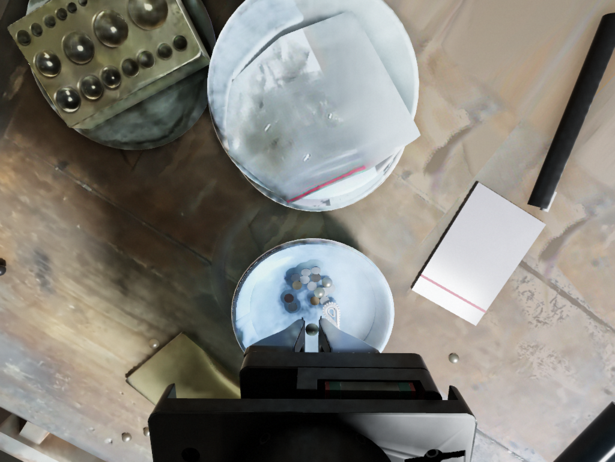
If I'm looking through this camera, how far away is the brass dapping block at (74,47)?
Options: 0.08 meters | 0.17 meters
0.17 meters
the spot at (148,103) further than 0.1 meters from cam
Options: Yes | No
Yes
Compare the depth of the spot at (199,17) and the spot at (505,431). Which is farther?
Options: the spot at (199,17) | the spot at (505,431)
the spot at (505,431)
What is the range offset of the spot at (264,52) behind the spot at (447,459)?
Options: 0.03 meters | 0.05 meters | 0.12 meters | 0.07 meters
0.05 meters
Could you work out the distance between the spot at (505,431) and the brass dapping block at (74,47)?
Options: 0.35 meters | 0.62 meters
0.35 meters
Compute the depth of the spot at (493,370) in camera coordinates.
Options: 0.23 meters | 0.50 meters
0.23 meters
